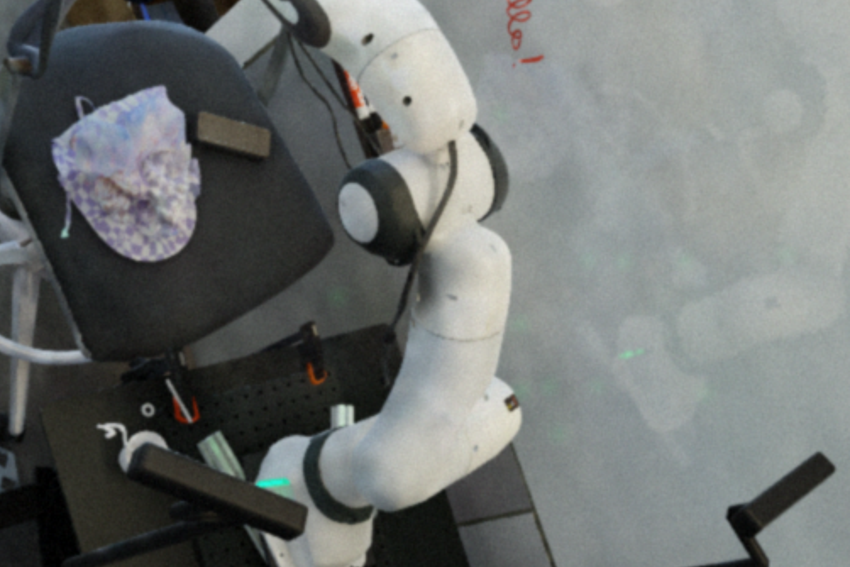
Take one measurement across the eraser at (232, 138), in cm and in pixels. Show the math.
Real size ≈ 12.9 cm
Edge pixels: (191, 127), (268, 148)
Size in pixels = sqrt((268 - 191)^2 + (148 - 127)^2) = 80 px
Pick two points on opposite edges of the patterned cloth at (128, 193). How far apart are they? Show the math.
Real size ≈ 24.2 cm
Edge pixels: (119, 99), (136, 260)
Size in pixels = sqrt((136 - 119)^2 + (260 - 99)^2) = 162 px
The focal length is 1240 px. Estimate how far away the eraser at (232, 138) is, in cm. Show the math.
Depth = focal length * real size / size in pixels = 1240 * 12.9 / 80 = 199.9 cm
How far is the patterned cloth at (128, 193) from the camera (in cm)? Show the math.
Depth = focal length * real size / size in pixels = 1240 * 24.2 / 162 = 185.2 cm
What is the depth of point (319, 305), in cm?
235.9
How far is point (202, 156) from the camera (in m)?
2.007
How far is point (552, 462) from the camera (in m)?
1.991
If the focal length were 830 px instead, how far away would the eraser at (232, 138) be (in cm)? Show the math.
Depth = focal length * real size / size in pixels = 830 * 12.9 / 80 = 133.8 cm
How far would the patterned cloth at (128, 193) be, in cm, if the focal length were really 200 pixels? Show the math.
Depth = focal length * real size / size in pixels = 200 * 24.2 / 162 = 29.9 cm
